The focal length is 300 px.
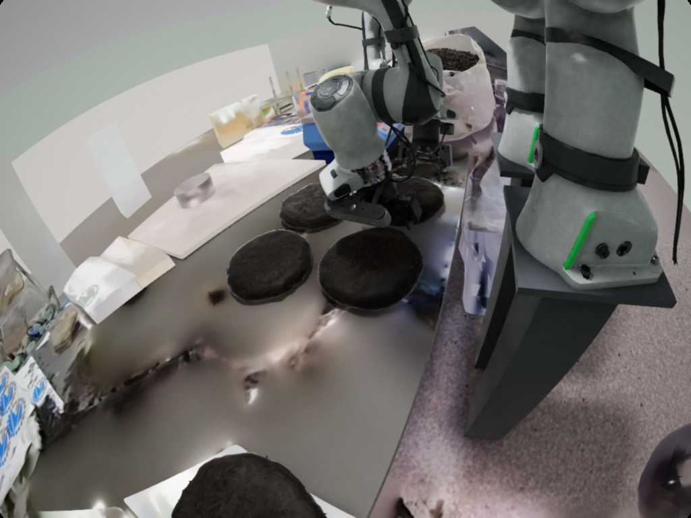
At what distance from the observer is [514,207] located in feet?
1.25

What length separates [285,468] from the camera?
29.0 cm

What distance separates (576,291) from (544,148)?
157 millimetres

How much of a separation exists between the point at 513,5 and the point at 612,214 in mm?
334

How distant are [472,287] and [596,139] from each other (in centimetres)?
94.7

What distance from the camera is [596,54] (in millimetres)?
147

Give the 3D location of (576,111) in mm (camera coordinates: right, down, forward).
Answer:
(210, -134, 187)

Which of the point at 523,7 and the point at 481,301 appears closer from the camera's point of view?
the point at 523,7

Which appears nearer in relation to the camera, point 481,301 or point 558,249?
point 558,249

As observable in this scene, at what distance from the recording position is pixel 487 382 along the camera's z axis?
64.7 centimetres

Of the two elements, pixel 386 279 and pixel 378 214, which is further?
pixel 386 279

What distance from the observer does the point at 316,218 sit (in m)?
0.71

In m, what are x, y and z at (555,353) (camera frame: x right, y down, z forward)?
(0.357, 0.160, 0.397)

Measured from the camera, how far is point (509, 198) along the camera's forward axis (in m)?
0.40

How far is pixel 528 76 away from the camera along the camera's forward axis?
369 mm

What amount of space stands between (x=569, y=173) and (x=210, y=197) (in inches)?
42.25

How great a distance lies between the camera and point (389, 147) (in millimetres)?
963
